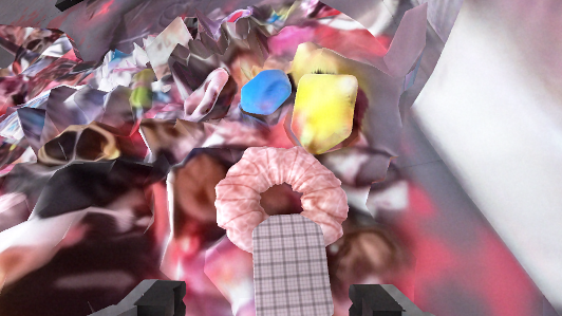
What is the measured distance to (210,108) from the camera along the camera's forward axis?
199 mm

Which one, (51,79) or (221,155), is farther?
(51,79)

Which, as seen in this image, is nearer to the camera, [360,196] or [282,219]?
[282,219]

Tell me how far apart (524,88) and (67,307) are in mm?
235

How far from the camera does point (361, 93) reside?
0.553ft

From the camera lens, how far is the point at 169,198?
13.7 cm

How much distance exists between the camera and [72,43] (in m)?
0.377

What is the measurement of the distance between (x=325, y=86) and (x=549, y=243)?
14.0 centimetres

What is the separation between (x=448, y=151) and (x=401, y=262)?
79 millimetres

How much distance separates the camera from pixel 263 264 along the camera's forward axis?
12.0 cm

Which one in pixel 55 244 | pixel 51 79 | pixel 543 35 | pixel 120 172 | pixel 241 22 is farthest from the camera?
pixel 51 79

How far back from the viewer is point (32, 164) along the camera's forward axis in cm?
17.7

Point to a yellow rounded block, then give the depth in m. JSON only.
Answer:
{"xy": [328, 128], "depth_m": 0.167}

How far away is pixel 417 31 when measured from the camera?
164 millimetres

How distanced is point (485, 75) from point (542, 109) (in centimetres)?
2.5

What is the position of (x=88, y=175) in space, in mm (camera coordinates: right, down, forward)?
(-153, 14, 156)

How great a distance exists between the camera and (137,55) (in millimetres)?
287

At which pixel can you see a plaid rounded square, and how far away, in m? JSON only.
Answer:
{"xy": [294, 277], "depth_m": 0.122}

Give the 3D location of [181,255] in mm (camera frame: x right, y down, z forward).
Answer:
(-64, 62, 132)
